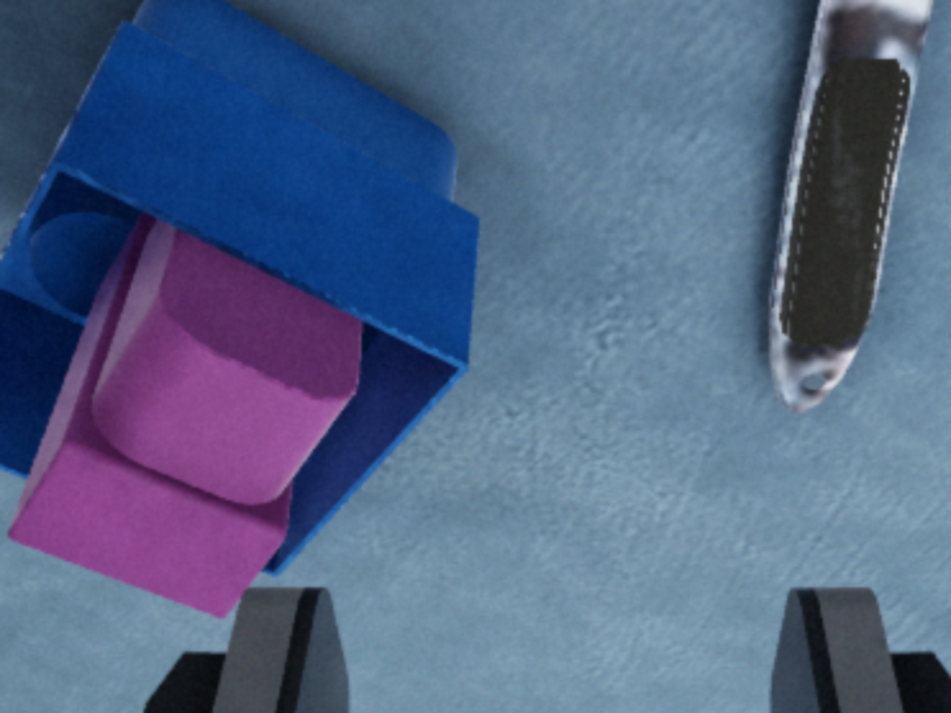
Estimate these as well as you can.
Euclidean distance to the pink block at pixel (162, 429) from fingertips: 7.1 centimeters
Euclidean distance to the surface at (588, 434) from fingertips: 16.6 centimeters
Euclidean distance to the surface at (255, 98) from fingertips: 11.5 centimeters
